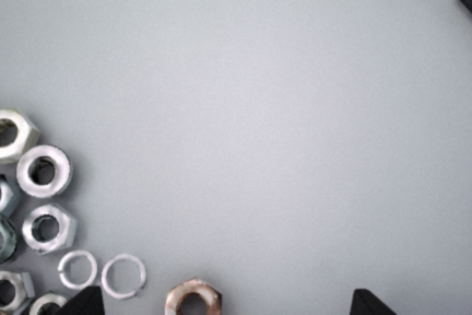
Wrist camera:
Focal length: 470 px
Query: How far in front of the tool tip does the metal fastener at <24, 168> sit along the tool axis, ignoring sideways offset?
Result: 42 millimeters
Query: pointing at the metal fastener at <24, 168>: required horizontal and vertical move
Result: left 60 millimeters; up 13 millimeters
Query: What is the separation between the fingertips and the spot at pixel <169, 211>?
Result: 46 millimeters
